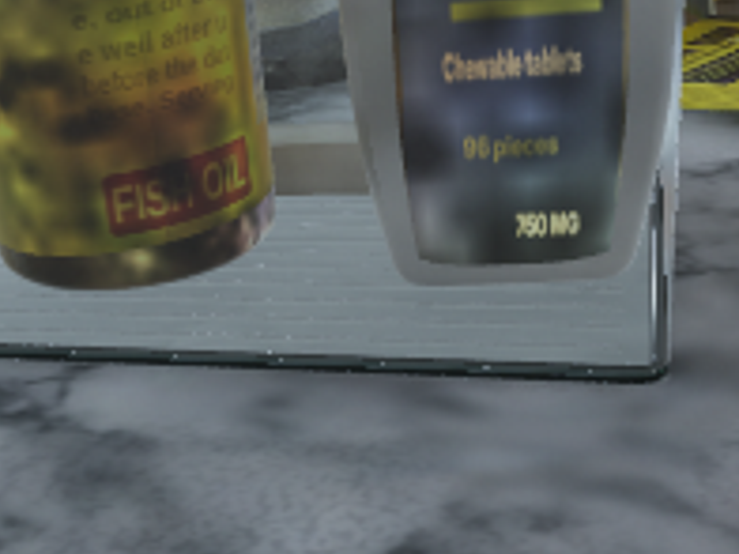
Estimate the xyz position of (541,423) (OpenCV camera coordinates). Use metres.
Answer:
(0.032, 0.028, 0.222)

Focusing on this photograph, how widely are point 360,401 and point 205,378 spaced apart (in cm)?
3.7

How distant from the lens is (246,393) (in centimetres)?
24.1

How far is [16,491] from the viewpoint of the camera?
0.690ft

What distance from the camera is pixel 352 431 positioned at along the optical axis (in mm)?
224

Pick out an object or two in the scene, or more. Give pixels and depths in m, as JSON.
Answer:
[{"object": "clear bin", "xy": [401, 77], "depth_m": 0.216}]

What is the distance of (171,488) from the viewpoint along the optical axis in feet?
0.68

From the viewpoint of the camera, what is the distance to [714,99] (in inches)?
16.69

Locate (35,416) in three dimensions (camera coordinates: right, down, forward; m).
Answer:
(-0.071, 0.030, 0.238)

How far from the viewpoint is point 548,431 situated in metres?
0.22

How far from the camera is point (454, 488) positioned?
0.666ft

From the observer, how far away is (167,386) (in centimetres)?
24.7
